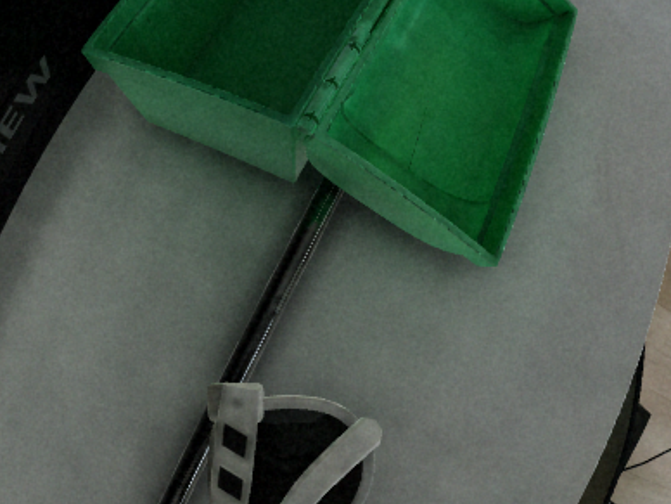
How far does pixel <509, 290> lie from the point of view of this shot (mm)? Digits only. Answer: 178
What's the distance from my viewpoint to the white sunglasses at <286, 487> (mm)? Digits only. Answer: 117
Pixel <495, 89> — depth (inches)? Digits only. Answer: 7.3
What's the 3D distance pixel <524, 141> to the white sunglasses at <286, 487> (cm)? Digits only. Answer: 14.8
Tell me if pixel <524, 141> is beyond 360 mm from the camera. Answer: No.
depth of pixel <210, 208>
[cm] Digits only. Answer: 17.7
